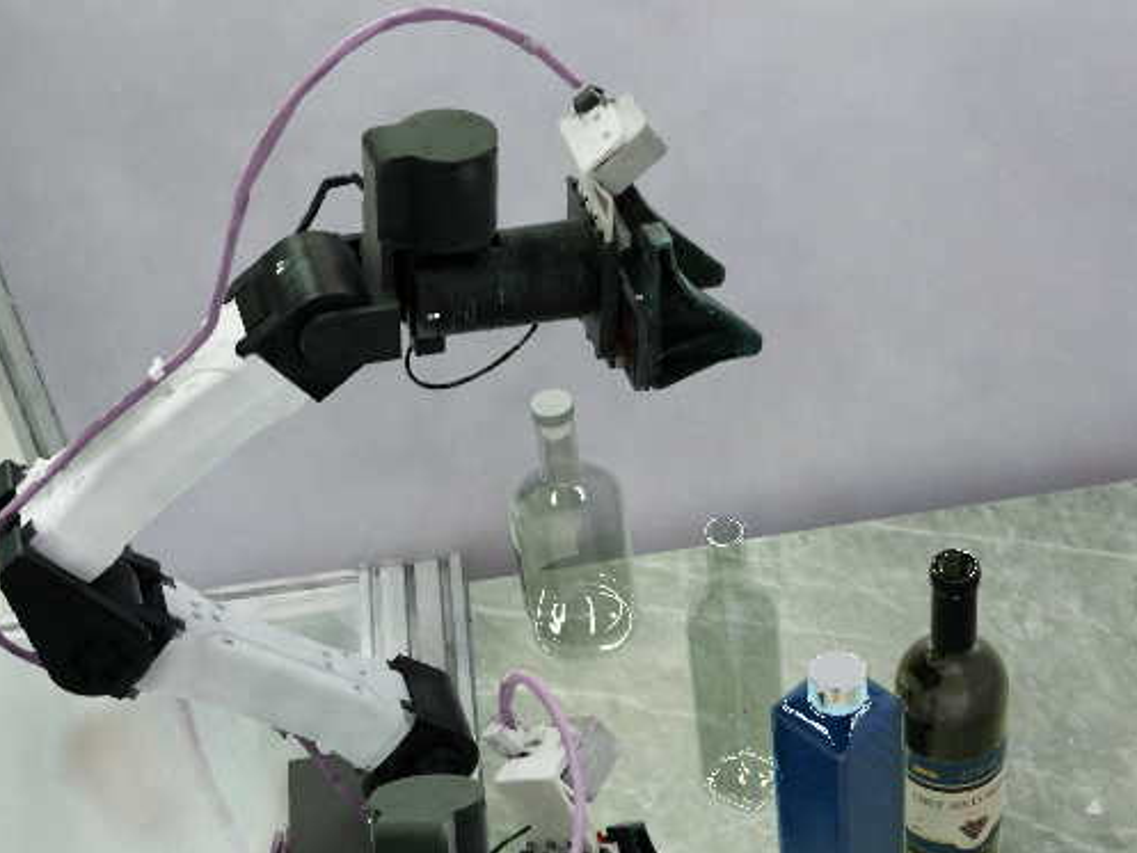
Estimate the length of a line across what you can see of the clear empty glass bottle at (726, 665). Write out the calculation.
True span ≈ 6.5 cm
Edges: (688, 669), (782, 661)
Span in the image = √((782 - 688)² + (669 - 661)²) = 94 px
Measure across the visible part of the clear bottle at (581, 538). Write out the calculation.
True span ≈ 8.7 cm
Edges: (515, 550), (629, 531)
Span in the image = √((629 - 515)² + (550 - 531)²) = 116 px
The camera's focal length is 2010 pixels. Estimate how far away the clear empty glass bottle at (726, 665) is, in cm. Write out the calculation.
Depth = focal length × true span / span in the image = 2010 × 6.5 / 94 = 139.0 cm
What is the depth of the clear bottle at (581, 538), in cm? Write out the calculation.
Depth = focal length × true span / span in the image = 2010 × 8.7 / 116 = 150.8 cm
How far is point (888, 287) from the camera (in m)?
1.548
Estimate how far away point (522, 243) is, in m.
1.139
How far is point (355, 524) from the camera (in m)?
1.667
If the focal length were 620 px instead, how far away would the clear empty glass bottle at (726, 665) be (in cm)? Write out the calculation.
Depth = focal length × true span / span in the image = 620 × 6.5 / 94 = 42.9 cm
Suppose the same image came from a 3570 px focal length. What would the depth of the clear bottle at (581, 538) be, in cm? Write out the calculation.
Depth = focal length × true span / span in the image = 3570 × 8.7 / 116 = 267.7 cm
